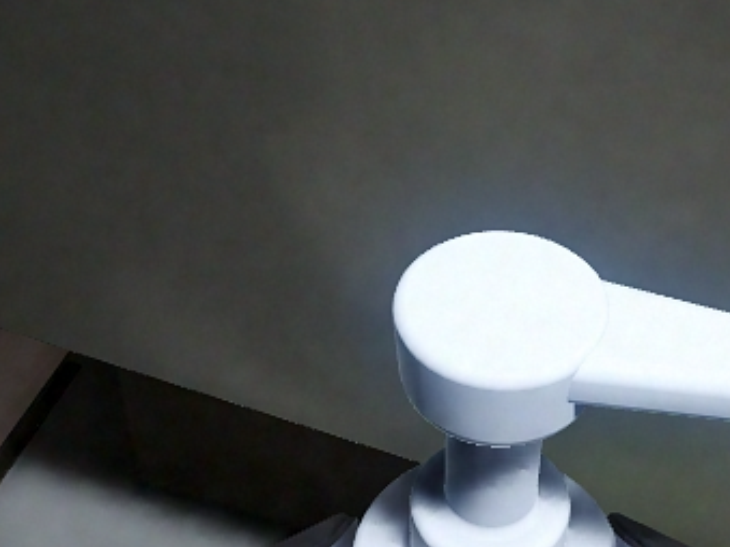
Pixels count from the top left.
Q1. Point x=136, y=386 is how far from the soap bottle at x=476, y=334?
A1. The real-world distance between the soap bottle at x=476, y=334 and point x=136, y=386 is approximately 0.264 m.

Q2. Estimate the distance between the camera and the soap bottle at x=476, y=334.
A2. Relative to the camera, the soap bottle at x=476, y=334 sits at a depth of 0.084 m.

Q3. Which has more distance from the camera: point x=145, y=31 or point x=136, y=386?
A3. Of point x=136, y=386 and point x=145, y=31, the more distant from the viewpoint is point x=136, y=386.

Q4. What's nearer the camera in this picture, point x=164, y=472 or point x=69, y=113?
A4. Between point x=69, y=113 and point x=164, y=472, the nearer to the camera turns out to be point x=69, y=113.

